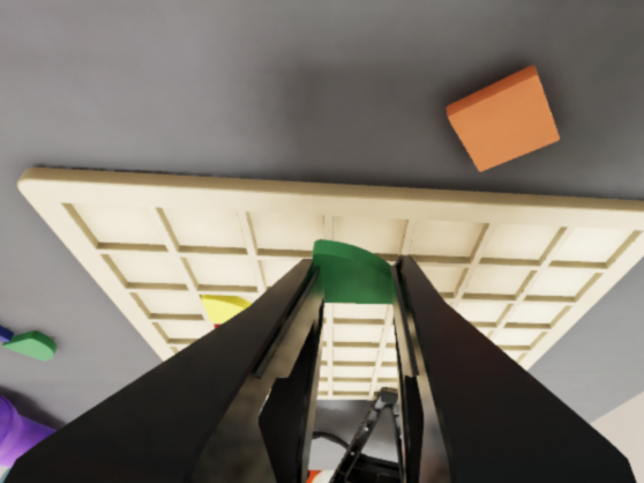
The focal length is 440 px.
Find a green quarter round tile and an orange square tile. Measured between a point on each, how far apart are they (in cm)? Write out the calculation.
Green quarter round tile: pixel (29, 347), depth ≈ 24.0 cm
Orange square tile: pixel (498, 109), depth ≈ 12.0 cm
Offset in the image plane ≈ 24.3 cm
Depth offset = 24.0 - 12.0 = 12.0 cm
Distance = sqrt(offset in the image plane^2 + depth offset^2) = sqrt(24.3^2 + 12.0^2) = 27.1 cm
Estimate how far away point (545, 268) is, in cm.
18.4
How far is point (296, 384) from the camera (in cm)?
10.7
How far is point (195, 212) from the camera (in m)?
0.155
